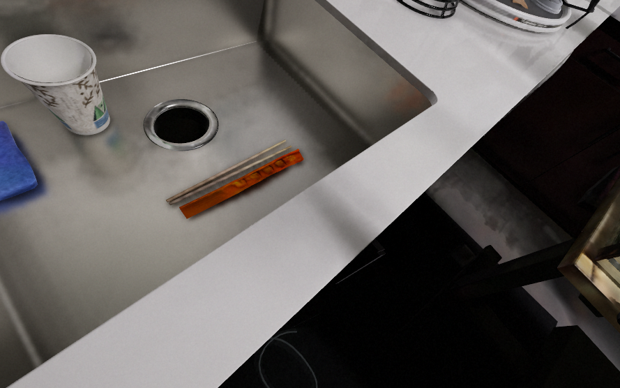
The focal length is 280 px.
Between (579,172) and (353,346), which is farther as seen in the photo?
(579,172)

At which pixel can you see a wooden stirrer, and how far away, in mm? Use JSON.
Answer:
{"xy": [227, 176], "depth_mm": 449}

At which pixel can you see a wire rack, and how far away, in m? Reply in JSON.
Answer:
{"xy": [445, 8], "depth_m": 0.527}

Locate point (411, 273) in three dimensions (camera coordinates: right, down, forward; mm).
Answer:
(455, 351, 1204)

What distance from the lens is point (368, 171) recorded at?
304 millimetres

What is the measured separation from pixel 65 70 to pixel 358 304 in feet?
3.498

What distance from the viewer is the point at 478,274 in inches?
37.23

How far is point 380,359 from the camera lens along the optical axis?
3.317 feet

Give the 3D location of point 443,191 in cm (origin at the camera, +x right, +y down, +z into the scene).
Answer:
(74.1, -1.5, 149.2)

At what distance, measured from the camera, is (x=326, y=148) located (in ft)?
1.738

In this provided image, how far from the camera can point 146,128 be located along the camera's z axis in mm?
466

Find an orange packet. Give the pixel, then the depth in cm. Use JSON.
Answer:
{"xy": [271, 169], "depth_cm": 47.2}

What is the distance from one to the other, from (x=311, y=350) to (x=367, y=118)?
831mm

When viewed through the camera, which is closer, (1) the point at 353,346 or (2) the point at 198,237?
(2) the point at 198,237

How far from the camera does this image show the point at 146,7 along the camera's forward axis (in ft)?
1.449

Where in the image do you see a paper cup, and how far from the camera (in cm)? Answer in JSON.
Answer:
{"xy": [61, 75], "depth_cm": 40.6}

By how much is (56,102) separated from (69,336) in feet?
0.929

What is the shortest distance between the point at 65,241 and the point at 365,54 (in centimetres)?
51.3

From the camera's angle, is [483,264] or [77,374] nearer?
[77,374]

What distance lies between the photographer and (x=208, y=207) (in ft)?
1.367

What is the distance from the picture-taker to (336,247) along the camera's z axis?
25.2 cm
